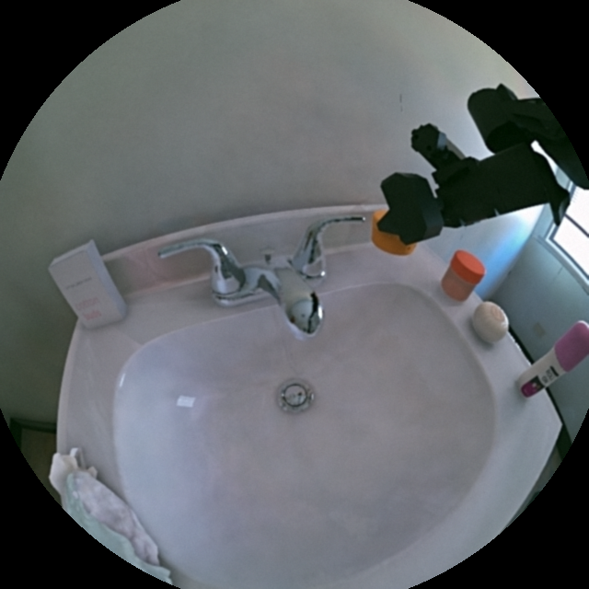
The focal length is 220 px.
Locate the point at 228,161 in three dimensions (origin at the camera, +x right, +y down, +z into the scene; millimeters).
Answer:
(-75, -152, 209)

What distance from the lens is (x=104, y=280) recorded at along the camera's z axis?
183 mm

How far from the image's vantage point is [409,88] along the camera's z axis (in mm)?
181

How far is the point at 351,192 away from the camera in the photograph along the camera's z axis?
293mm

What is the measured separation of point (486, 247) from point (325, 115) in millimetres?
801

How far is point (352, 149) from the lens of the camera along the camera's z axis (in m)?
0.24

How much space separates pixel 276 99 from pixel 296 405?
40.3 cm

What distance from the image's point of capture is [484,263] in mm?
688

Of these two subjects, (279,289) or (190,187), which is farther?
(190,187)

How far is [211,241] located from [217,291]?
0.188 ft

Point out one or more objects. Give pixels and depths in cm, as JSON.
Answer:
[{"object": "white box", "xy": [88, 294], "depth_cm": 17.6}, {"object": "white round soap", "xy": [492, 323], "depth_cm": 19.1}, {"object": "chrome faucet", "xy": [263, 277], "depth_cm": 21.5}, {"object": "orange tub", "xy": [398, 248], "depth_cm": 25.3}, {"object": "tap lever", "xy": [306, 250], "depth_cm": 24.0}]

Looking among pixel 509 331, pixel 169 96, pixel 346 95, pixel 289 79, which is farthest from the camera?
pixel 509 331

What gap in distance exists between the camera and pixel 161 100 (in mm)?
128

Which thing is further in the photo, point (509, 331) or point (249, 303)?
point (509, 331)

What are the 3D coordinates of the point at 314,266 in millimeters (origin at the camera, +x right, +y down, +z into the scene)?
(23, -32, 249)

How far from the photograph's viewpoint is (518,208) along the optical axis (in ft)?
0.35

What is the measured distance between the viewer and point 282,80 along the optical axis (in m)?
0.15

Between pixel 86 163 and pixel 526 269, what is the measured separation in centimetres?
199.7
